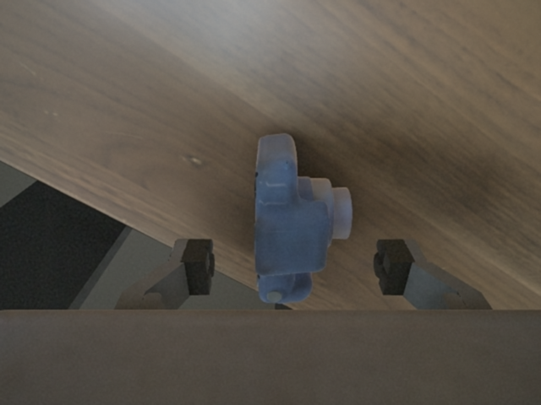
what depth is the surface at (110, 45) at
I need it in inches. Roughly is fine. Maybe 7 inches.
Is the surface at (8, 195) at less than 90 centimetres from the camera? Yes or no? no
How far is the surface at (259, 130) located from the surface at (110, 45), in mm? ~82 millimetres
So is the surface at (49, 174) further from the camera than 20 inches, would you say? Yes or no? no
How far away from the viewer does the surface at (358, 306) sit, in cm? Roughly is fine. Estimated at 25 centimetres.
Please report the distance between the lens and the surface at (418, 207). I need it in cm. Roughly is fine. The surface at (418, 207) sits about 21 centimetres away.
